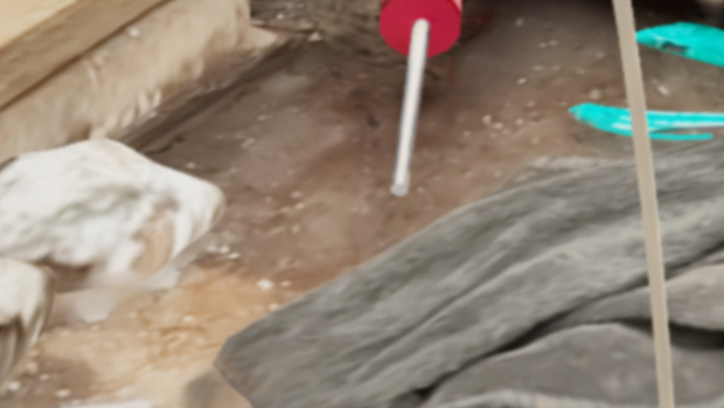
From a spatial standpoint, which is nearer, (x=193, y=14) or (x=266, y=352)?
(x=266, y=352)

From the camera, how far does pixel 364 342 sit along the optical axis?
0.551m

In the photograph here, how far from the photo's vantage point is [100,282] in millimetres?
624

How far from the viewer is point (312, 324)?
57.6 centimetres

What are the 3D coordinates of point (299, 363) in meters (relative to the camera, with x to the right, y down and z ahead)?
(-0.017, 0.043, 0.550)

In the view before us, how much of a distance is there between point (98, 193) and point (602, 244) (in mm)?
161

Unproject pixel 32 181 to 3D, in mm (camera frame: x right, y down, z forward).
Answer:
(-102, -7, 635)

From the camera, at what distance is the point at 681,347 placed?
510 millimetres

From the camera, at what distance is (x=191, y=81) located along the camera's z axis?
0.726 meters

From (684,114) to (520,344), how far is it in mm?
164

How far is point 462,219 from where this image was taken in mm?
598

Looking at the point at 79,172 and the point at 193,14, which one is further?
the point at 193,14

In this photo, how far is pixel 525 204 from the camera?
23.33 inches

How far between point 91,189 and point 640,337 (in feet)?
0.643

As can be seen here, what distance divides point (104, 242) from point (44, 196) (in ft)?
0.086

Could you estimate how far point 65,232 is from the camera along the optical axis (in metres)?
0.621

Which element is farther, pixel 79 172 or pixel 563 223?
pixel 79 172
